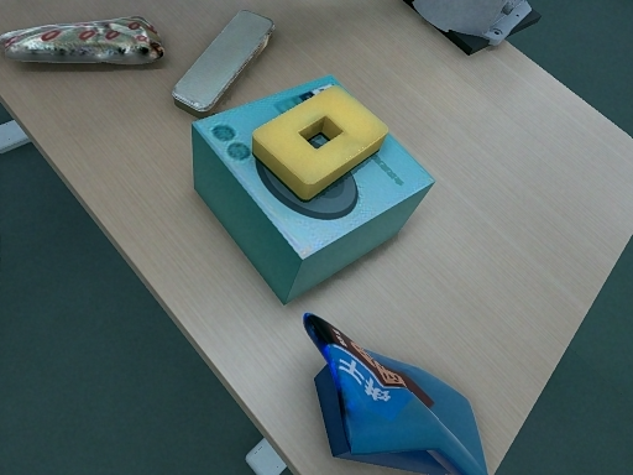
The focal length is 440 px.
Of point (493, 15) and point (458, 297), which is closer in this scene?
point (458, 297)

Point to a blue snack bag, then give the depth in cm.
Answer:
(438,428), 27.5 cm

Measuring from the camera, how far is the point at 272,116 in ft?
1.257

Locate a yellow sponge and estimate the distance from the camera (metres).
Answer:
(307, 121), 0.355 metres

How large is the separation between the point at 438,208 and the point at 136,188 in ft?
1.042

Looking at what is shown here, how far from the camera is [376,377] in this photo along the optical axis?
30.0 cm

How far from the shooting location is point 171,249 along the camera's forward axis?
399 millimetres

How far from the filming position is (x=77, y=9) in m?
0.529

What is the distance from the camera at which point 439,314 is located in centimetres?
42.4

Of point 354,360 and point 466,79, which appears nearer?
point 354,360

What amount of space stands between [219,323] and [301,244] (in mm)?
110

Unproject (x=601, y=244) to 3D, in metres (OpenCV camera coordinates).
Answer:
(0.336, 0.008, 0.518)

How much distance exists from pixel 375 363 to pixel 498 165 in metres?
0.351

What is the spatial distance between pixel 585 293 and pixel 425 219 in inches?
7.46

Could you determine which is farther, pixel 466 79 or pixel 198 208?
pixel 466 79

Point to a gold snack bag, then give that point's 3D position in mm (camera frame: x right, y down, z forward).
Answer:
[57, 40], at (-267, -203, 452)

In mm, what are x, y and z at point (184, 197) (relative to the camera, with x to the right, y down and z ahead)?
(-129, -39, 429)

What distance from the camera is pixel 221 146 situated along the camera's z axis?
35.5 cm

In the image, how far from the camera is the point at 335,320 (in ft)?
1.306

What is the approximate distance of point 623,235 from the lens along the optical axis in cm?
53.4

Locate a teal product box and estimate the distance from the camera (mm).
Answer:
[276,230], 330 mm

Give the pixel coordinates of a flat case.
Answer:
[205,98]
